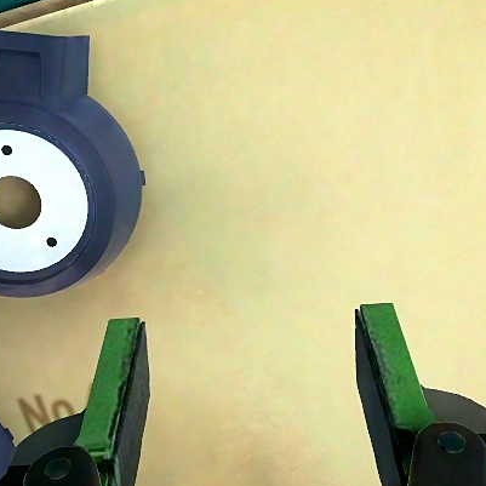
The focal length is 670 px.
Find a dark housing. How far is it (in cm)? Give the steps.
Location: (97, 183)
Endpoints: (15, 298), (42, 34)
Size in the image = √((42 − 15)² + (298 − 34)²) = 265 px
True size ≈ 10.6 cm
Depth = focal length × true size / size in the image = 670 × 10.6 / 265 = 26.8 cm
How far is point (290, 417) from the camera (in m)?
0.321
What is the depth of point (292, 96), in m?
0.279
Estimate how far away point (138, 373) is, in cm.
14.1
